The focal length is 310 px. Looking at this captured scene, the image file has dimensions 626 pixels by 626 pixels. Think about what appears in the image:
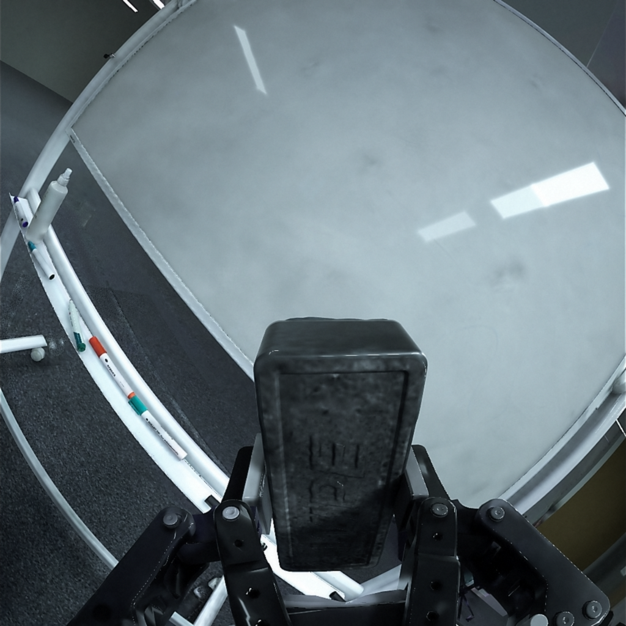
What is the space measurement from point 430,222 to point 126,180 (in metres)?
0.527

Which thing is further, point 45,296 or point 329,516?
point 45,296

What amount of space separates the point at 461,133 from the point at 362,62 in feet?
0.666

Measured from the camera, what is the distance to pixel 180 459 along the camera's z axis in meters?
0.463

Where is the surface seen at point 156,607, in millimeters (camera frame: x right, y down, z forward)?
(-46, 87, 54)

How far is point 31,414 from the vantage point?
82.7cm

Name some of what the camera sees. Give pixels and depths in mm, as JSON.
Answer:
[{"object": "black whiteboard eraser", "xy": [328, 392], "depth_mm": 87}, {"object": "white spray bottle", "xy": [38, 228], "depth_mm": 478}, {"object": "white marker", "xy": [181, 455], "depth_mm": 462}]

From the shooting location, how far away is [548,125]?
1.155 ft

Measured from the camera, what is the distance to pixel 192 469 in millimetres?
472

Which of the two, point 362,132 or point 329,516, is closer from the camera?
point 329,516

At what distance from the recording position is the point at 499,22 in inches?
13.64

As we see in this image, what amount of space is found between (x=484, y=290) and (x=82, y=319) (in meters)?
0.709

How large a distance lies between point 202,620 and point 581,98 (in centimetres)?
171.7

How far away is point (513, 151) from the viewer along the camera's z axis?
0.369m

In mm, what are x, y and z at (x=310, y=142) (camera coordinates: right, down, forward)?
(-4, -255, 418)

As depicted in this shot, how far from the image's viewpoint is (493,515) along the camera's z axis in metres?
0.070

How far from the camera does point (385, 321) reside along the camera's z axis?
103 mm

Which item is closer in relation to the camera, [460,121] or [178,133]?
[460,121]
